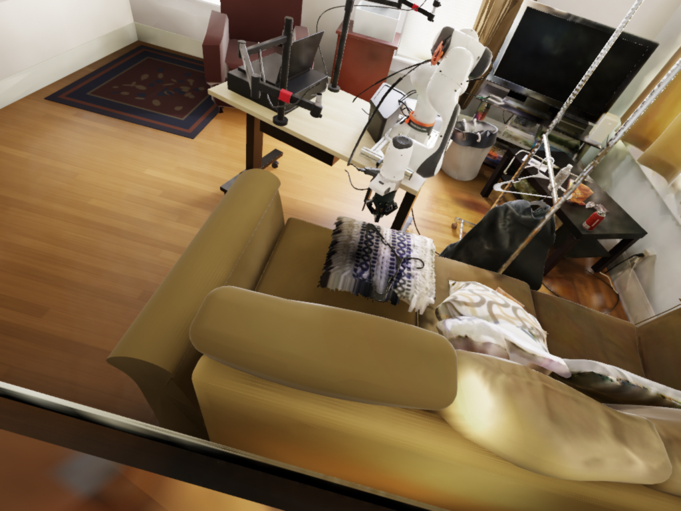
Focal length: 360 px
> When you look at this picture and think about how far things are from the camera, which would you say is nearer, the white cloth located at column 479, row 340 or the metal clothes rack located at column 614, row 138?
A: the white cloth B: the metal clothes rack
A
> Would you say the dark clothes hanger located at column 376, row 295 lies more than 2 ft from where the camera is?
A: Yes B: No
A
> In this picture, how far from the camera is pixel column 56, row 372?
A: 23.7 ft B: 5.0 ft C: 10.9 ft
B
> Not the pixel distance, the real one: how far is pixel column 334, row 192 from the white cloth located at column 479, row 340?
A: 3.3 ft B: 5.9 ft
B
> What's the range from the camera to the wavy patterned pillow located at column 501, row 313?
A: 2.3 ft B: 4.2 ft
B
> What's the range from the camera to pixel column 444, row 151?
A: 2.1 ft B: 4.1 ft
B
> How much farther than the patterned woven furnishing located at column 410, row 278 is pixel column 127, row 162 from the camera?
A: 2.0 ft B: 3.4 ft C: 5.8 ft
B
> Based on this photo, what's the distance between the metal clothes rack located at column 614, row 138 and the wavy patterned pillow located at column 501, row 313?
A: 1.2 ft B: 0.6 ft C: 2.5 ft
C
